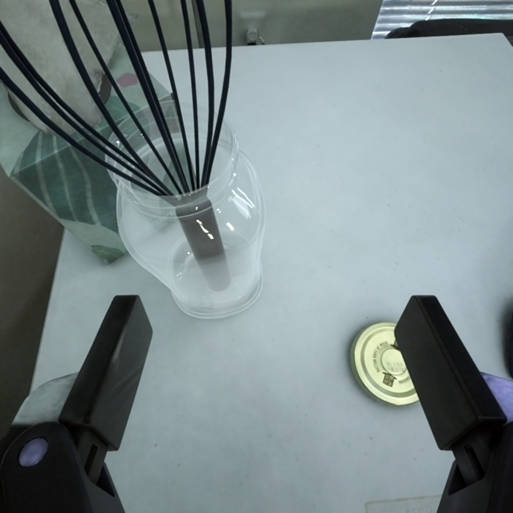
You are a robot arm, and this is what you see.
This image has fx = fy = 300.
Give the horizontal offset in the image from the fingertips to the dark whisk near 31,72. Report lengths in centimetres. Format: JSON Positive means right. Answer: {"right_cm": -7.4}
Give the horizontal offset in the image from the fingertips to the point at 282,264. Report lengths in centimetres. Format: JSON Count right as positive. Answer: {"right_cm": 2.0}
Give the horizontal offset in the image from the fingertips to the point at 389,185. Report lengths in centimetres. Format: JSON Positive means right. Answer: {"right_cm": 14.2}
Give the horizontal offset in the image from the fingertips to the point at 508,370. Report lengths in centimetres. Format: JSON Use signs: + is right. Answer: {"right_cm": 20.6}
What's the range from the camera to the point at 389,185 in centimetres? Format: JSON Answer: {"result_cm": 33.4}
